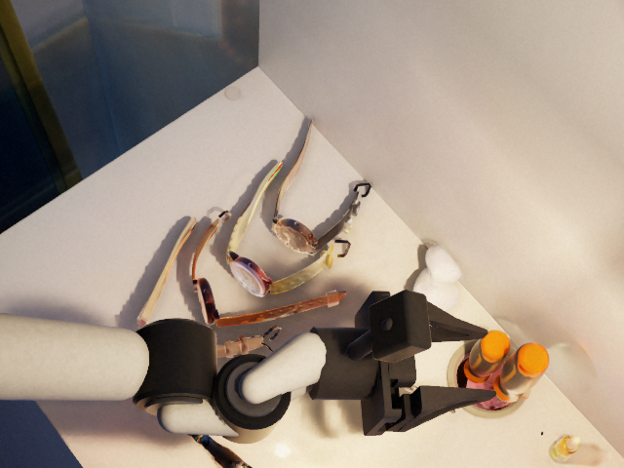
Of point 37,74 and point 281,18, which one is farther from the camera?
Answer:
point 37,74
How much distance separates the camera from the large white cotton wad at 445,292?
Answer:
0.95 m
Now find how far the large white cotton wad at 445,292 is from the beige strap watch at 181,240.
Answer:
0.25 m
Guess how far point 175,0 is from the lens.
Answer:
1.26 m
How far off is the beige strap watch at 181,240 from whoever took this picture?
Answer:
0.98 m
